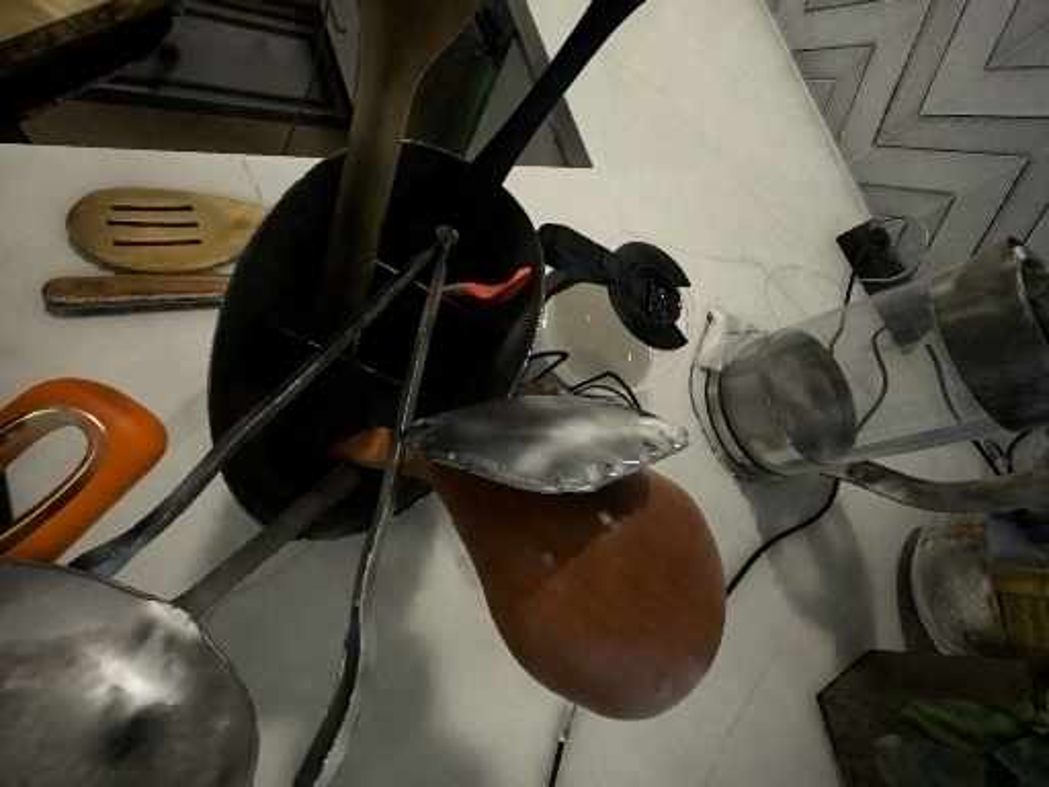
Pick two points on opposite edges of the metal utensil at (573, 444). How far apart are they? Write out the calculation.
Real span ≈ 8.2 cm
Opposite edges: (400, 444), (690, 444)
Apparent span = 690 − 400 = 290 px
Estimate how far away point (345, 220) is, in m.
0.197
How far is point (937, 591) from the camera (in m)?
0.461
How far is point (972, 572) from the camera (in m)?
0.437
